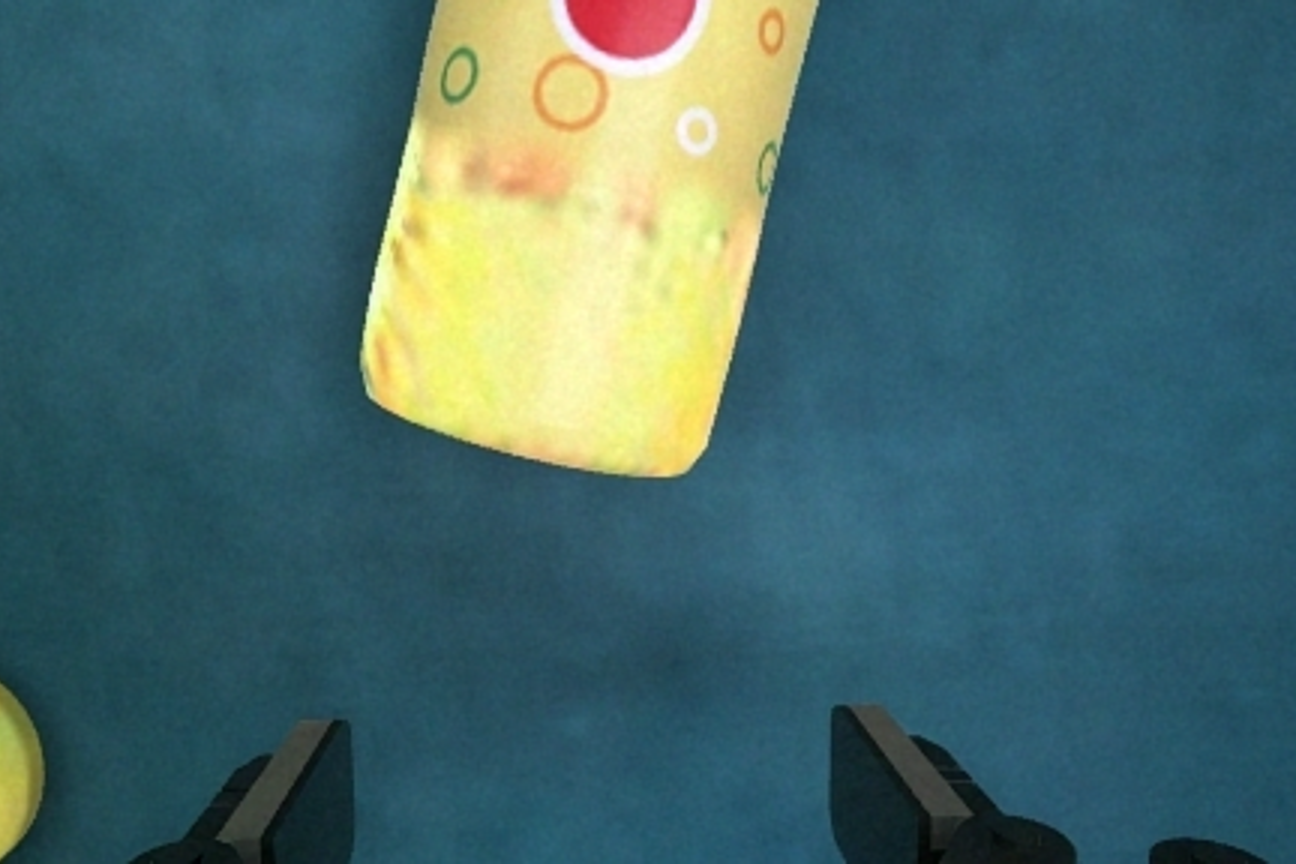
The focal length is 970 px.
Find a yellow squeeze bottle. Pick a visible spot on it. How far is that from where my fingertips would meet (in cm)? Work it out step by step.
Where the fingertips would meet: pixel (593, 766), depth ≈ 15.1 cm
Yellow squeeze bottle: pixel (637, 223), depth ≈ 13.3 cm
Forward = object depth − fingertip depth = 13.3 − 15.1 = -1.8 cm
Right of the fingertips ≈ 0.6 cm
Down from the fingertips ≈ -8.1 cm
Total distance = √(forward² + right² + down²) = √((-1.8)² + 0.6² + (-8.1)²) = 8.3 cm
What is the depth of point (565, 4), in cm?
12.9
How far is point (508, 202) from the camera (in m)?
0.13
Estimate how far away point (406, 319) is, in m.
0.14
